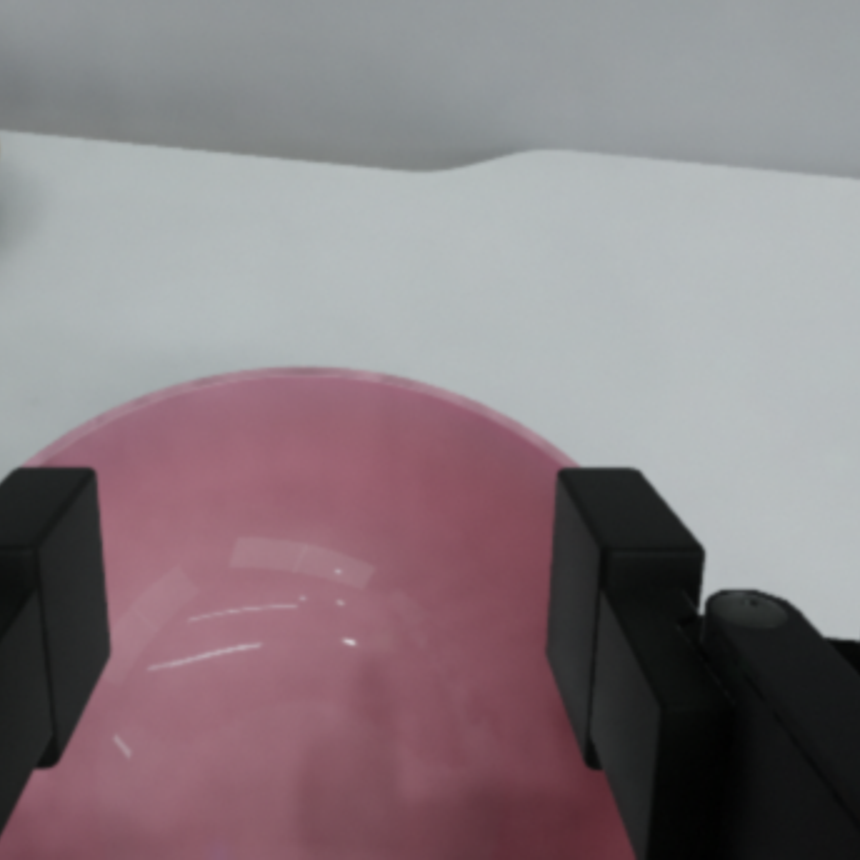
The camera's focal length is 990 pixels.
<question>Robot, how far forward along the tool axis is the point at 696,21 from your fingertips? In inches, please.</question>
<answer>11.8 in</answer>
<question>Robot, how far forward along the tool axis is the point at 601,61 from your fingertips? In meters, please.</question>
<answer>0.313 m</answer>
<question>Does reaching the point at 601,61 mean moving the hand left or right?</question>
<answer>right</answer>
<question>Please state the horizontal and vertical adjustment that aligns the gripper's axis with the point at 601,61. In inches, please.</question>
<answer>right 3.6 in, up 2.3 in</answer>
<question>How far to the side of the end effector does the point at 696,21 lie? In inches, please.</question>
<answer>right 4.8 in</answer>
